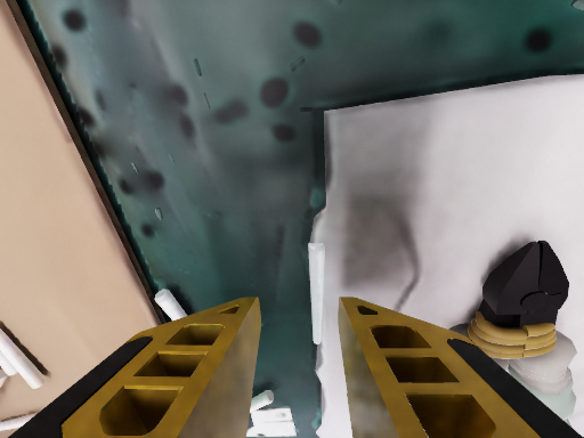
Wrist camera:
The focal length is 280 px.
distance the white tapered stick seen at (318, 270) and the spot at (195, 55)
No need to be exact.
0.07 m.
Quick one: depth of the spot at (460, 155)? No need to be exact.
0.08 m.
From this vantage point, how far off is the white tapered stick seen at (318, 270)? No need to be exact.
0.10 m.
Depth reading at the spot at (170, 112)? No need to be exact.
0.08 m.
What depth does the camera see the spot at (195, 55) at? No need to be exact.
0.07 m.
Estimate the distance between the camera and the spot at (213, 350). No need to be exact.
0.06 m.
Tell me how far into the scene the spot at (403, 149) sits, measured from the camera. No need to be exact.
0.08 m.
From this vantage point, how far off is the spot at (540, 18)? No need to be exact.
0.06 m.
